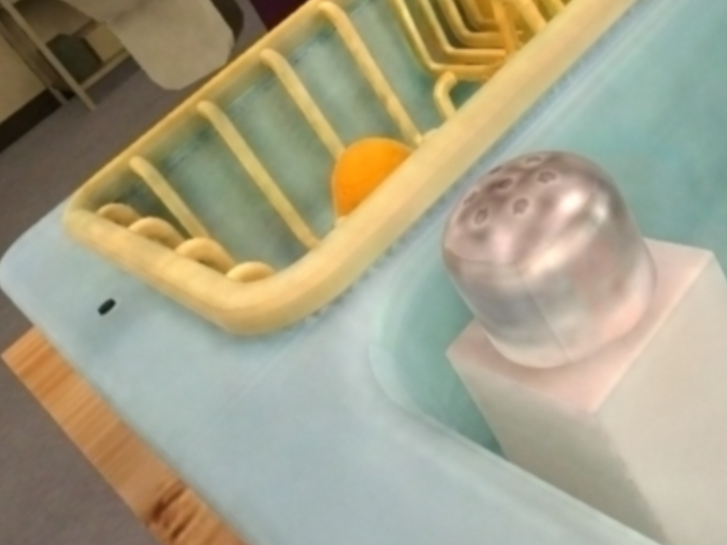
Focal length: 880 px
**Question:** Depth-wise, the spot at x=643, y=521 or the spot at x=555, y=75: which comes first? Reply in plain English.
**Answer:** Of the spot at x=643, y=521 and the spot at x=555, y=75, the camera is closer to the spot at x=643, y=521.

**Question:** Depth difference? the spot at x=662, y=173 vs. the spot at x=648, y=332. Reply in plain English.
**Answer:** Behind the spot at x=648, y=332, at a greater camera distance, sits the spot at x=662, y=173, by 0.072 metres.

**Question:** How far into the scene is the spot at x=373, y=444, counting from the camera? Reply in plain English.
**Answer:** From where the picture was taken, the spot at x=373, y=444 is about 0.122 metres away.

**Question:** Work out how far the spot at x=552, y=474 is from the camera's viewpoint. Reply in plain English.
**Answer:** Seen from the camera, the spot at x=552, y=474 lies at a depth of 0.131 metres.

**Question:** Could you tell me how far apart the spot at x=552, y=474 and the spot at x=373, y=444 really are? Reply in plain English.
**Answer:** Measured point to point, the spot at x=552, y=474 and the spot at x=373, y=444 are 0.029 metres apart.

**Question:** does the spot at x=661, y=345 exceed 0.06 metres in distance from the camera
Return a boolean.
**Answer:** True

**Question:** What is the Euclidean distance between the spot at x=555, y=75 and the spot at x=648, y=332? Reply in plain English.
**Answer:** distance from the spot at x=555, y=75 to the spot at x=648, y=332 is roughly 0.075 metres

